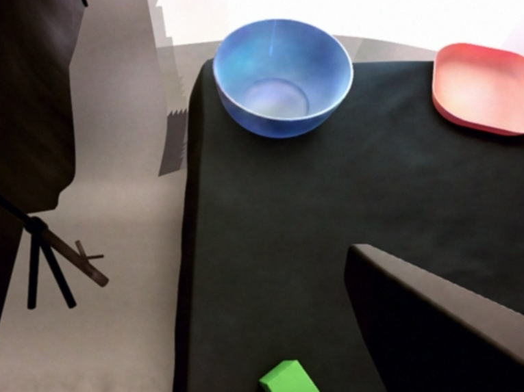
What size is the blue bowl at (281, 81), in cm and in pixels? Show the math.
Real size ~ 15.2 cm
Opposite edges: (219, 97), (348, 54)
Apparent size = sqrt((348 - 219)**2 + (97 - 54)**2) = 136 px
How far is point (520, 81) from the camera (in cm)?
44.6
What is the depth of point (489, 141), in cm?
41.1
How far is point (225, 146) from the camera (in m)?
0.414
